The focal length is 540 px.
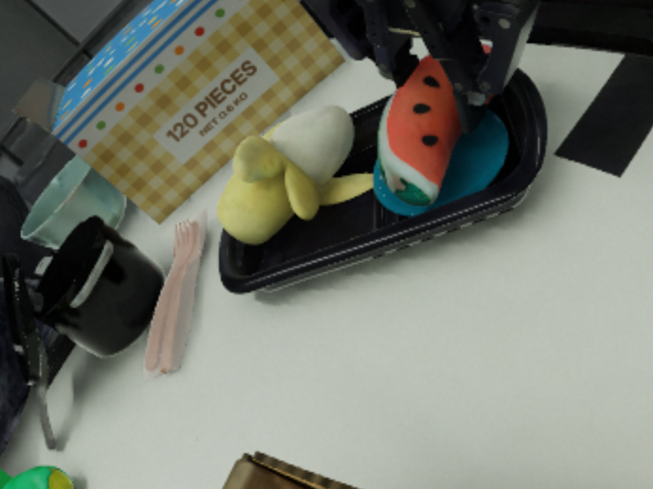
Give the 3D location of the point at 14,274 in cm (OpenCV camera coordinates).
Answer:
(-25.1, 2.1, 38.1)

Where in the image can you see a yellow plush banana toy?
(308,168)

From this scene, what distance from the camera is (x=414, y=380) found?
0.881 feet

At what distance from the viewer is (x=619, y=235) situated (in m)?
0.249

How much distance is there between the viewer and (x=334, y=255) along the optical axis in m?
0.323

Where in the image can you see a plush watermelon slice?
[427,131]

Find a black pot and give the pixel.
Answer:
[95, 299]

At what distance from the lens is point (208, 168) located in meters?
0.570

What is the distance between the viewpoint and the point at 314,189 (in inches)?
15.03

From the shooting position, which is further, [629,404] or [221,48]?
[221,48]

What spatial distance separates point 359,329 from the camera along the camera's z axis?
31.3 cm

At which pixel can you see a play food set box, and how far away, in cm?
[255,44], 52.1 cm

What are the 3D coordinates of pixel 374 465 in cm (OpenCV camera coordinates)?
(2.6, 10.7, 24.8)

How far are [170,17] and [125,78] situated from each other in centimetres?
7.6

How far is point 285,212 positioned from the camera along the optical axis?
0.386 meters

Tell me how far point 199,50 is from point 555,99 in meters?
0.340

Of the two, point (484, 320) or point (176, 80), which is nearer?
point (484, 320)

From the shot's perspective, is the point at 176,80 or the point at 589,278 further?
the point at 176,80

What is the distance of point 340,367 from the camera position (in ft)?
0.993

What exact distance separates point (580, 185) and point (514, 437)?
14.6 centimetres

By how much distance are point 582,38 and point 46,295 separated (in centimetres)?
57.3
